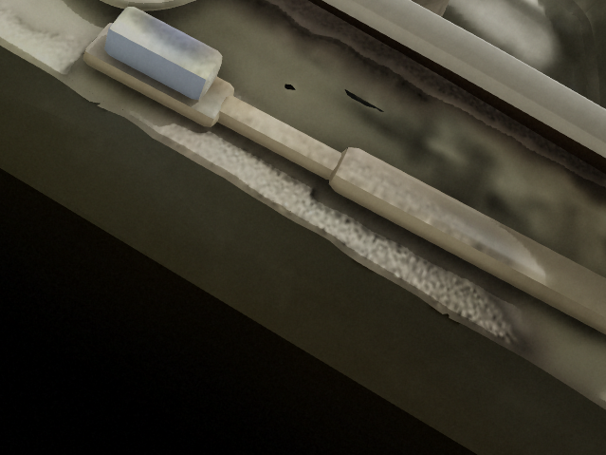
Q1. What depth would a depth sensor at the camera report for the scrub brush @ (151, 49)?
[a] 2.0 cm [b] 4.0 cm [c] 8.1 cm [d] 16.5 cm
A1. [d]

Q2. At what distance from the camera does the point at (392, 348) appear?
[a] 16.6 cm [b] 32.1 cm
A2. [a]

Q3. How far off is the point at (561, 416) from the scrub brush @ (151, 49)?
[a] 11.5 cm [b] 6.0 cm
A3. [a]

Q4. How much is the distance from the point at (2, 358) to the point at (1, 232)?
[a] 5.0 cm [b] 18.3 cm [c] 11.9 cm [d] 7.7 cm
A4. [d]

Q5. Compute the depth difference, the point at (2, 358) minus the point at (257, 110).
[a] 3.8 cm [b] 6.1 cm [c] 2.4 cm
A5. [b]

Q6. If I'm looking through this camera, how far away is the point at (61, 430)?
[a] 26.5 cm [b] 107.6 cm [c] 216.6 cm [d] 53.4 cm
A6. [a]

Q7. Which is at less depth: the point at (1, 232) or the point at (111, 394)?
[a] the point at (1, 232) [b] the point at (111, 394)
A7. [a]

